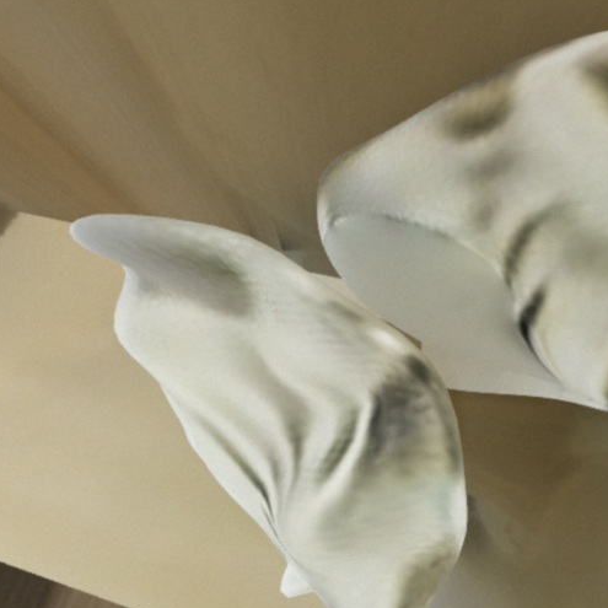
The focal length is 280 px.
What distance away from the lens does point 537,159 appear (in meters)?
0.063

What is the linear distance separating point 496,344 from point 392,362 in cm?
8.0

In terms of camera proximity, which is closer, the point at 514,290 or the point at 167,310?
the point at 514,290

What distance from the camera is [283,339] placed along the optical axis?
3.21 inches

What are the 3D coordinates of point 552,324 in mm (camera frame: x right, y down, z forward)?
(67, 5, 70)

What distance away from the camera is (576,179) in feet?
0.199

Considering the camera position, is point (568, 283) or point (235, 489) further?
point (235, 489)

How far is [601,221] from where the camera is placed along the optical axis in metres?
0.060

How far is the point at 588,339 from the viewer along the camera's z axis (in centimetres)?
6.0

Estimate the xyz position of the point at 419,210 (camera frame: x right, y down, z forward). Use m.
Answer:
(0.043, -0.035, 0.098)

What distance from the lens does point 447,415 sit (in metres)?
0.063

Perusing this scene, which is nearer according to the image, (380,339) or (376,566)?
(380,339)

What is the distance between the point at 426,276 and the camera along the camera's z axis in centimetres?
12.3

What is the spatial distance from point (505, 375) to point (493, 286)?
0.224 ft

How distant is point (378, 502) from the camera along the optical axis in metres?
0.066

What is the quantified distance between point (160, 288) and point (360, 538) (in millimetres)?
98
